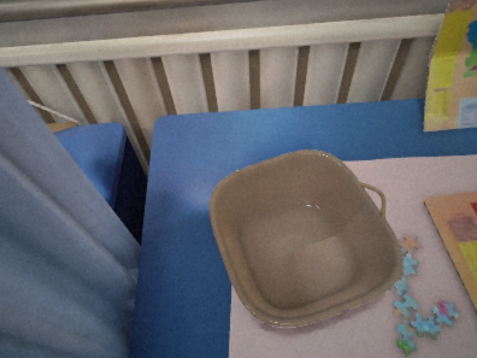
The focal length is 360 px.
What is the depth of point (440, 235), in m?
0.499
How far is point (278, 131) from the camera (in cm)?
64.8
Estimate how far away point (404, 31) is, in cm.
56.6
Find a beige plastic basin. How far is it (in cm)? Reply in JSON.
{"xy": [293, 212], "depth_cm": 54.4}
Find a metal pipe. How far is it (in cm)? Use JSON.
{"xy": [133, 3], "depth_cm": 51.5}
